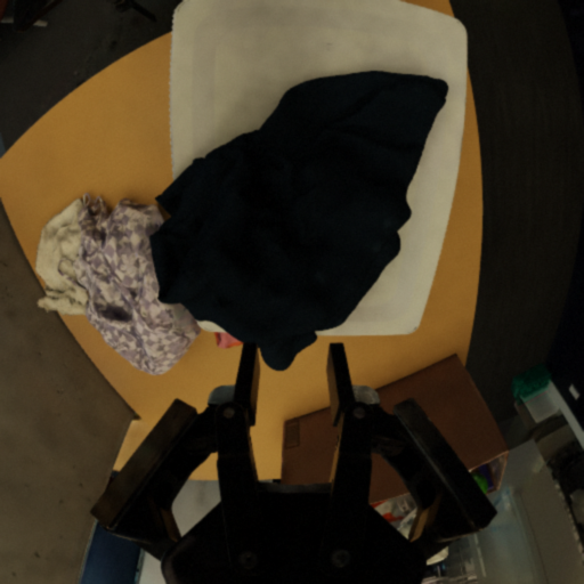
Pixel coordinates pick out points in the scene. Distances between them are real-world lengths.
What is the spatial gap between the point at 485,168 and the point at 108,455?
5.659 ft

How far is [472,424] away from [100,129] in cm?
82.3

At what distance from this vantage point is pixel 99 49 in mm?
715

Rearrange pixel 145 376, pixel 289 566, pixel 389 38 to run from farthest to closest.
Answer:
pixel 145 376, pixel 389 38, pixel 289 566

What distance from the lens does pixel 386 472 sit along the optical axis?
1.471 ft

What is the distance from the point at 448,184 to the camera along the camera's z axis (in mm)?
234

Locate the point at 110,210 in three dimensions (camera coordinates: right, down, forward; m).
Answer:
(-0.309, -0.139, 0.406)

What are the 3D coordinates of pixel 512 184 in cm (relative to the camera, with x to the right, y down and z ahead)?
(106.2, -51.9, 102.5)

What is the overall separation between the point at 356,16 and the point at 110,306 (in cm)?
47.7

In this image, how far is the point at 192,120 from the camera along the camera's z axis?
0.21m

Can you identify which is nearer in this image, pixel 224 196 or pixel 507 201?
pixel 224 196

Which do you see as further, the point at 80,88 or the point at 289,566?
the point at 80,88

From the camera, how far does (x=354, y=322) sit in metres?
0.32

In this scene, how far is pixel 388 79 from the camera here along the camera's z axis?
0.574ft

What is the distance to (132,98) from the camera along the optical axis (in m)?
0.31

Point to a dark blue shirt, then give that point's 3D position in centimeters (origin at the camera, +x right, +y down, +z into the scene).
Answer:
[303,181], at (0.9, -7.9, 19.5)

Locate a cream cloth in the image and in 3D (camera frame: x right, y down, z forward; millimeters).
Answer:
[59, 290], at (-448, -3, 427)

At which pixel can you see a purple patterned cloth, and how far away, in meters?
(103,270), 0.352 meters

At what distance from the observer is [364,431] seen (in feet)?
0.32

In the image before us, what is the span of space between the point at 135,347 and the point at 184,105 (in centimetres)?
39.9
